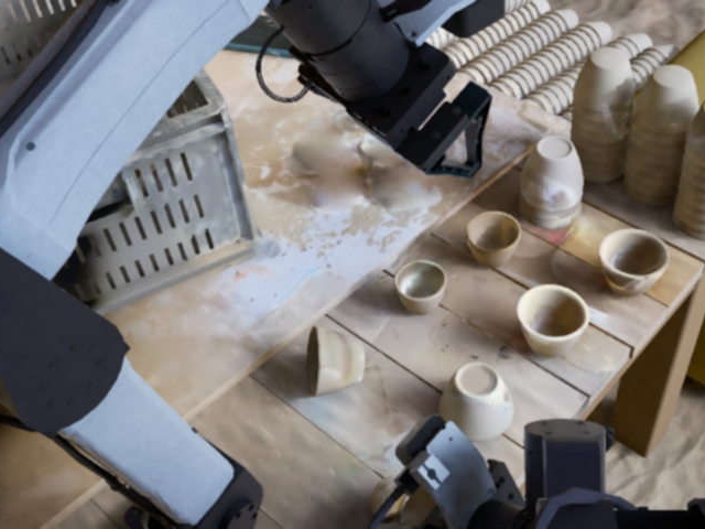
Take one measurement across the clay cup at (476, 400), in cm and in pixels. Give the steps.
Real size ~ 7.2 cm
Endpoints: (450, 379), (508, 426)
Apparent size = sqrt((508 - 450)**2 + (426 - 379)**2) = 75 px
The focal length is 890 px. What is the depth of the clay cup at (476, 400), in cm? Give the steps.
Depth = focal length * real size / apparent size = 890 * 7.2 / 75 = 85.4 cm
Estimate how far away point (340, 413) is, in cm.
85.7
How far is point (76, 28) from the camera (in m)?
0.40
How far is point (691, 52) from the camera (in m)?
1.56
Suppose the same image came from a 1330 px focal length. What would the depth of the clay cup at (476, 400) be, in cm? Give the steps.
Depth = focal length * real size / apparent size = 1330 * 7.2 / 75 = 127.7 cm
